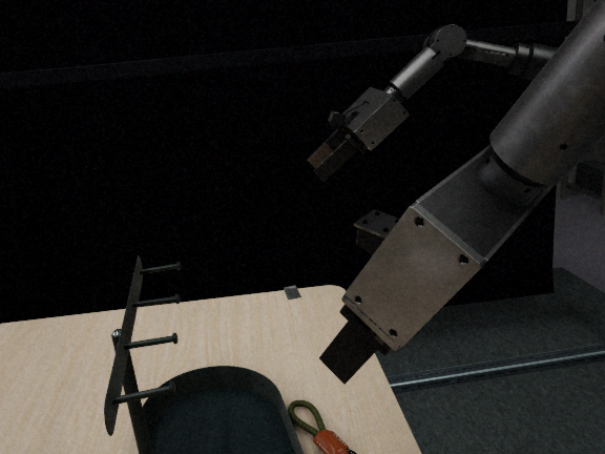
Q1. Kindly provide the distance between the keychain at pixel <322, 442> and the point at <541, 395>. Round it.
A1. About 1.5 m.

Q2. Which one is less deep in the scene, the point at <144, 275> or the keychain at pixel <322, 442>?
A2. The keychain at pixel <322, 442>.

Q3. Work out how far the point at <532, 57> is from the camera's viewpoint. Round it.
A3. About 0.9 m.

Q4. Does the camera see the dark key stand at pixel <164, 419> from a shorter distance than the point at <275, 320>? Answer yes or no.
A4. Yes.

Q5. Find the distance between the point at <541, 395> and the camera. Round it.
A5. About 1.8 m.

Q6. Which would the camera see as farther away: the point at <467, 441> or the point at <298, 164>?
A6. The point at <298, 164>.

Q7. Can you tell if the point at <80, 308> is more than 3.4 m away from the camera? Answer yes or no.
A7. No.

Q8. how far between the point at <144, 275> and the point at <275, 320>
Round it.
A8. About 1.1 m.

